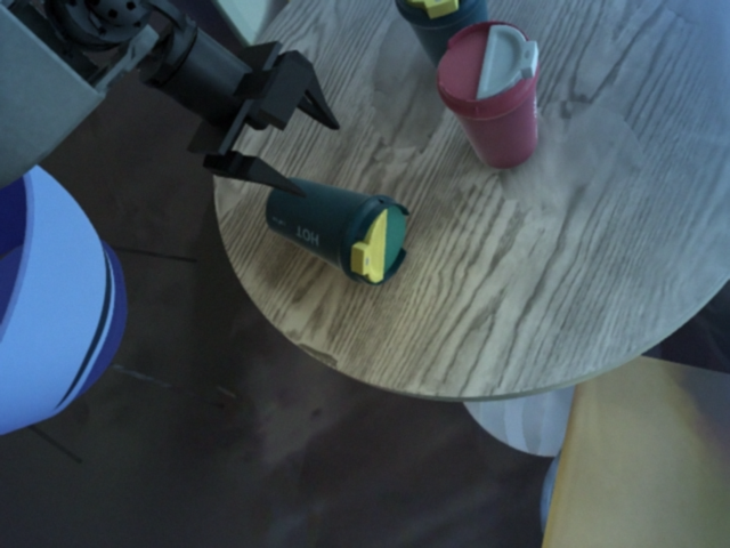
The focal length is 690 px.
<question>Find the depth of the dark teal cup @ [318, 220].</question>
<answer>It's roughly 65 cm from the lens.</answer>
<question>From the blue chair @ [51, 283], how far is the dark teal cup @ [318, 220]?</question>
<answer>I get 85 cm.</answer>
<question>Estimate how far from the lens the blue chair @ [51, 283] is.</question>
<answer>The depth is 130 cm.</answer>
